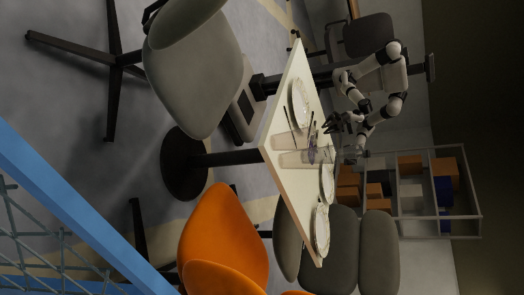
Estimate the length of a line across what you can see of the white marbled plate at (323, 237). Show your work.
Actual size ≈ 25.1 cm
Opposite edges: (322, 202), (322, 257)
Size in pixels = 257 - 202 = 55 px
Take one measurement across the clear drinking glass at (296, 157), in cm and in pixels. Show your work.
Actual size ≈ 16.1 cm
Opposite edges: (277, 157), (321, 157)
Size in pixels = 321 - 277 = 44 px
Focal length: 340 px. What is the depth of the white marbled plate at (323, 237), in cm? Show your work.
Depth = focal length × actual size / size in pixels = 340 × 25.1 / 55 = 155.2 cm
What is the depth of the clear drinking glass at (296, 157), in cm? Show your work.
Depth = focal length × actual size / size in pixels = 340 × 16.1 / 44 = 124.4 cm
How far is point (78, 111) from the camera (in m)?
1.371
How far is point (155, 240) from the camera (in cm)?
168.9
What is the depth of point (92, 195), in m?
1.390
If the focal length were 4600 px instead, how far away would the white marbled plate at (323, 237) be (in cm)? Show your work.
Depth = focal length × actual size / size in pixels = 4600 × 25.1 / 55 = 2099.3 cm
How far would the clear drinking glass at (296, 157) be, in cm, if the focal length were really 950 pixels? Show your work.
Depth = focal length × actual size / size in pixels = 950 × 16.1 / 44 = 347.6 cm
